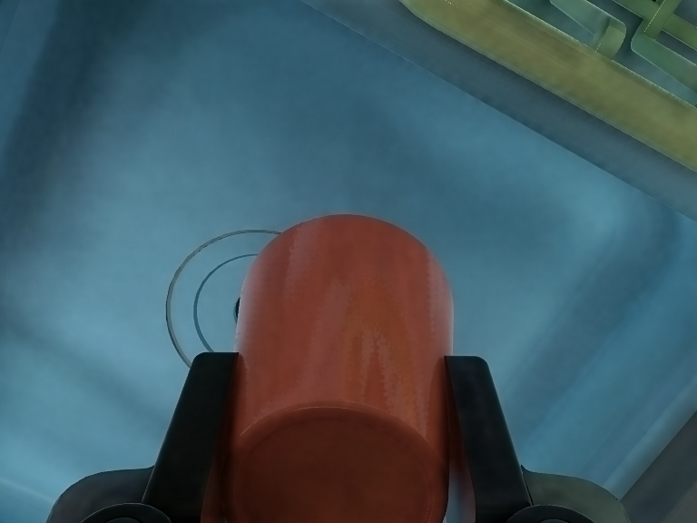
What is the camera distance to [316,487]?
4.27 inches

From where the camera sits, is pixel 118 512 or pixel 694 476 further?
pixel 694 476

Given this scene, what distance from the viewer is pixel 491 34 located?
0.488 feet

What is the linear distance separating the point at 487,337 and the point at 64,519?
17.1cm

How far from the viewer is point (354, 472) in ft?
0.35

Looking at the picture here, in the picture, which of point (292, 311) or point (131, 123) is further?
point (131, 123)

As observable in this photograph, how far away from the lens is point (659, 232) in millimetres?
228

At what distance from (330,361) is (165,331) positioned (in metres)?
0.15

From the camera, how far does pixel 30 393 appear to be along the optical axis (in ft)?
0.85

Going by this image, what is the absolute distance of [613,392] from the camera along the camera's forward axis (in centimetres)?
21.9

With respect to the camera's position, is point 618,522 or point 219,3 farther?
point 219,3

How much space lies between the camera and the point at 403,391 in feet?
0.35

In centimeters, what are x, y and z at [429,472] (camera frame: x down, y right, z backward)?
(2.8, 1.1, -10.6)

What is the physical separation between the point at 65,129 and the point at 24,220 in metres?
0.03

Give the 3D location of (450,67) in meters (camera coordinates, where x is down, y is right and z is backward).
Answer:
(-0.038, 0.020, -0.161)

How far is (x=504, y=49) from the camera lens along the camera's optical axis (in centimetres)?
15.0

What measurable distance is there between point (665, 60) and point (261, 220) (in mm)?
116
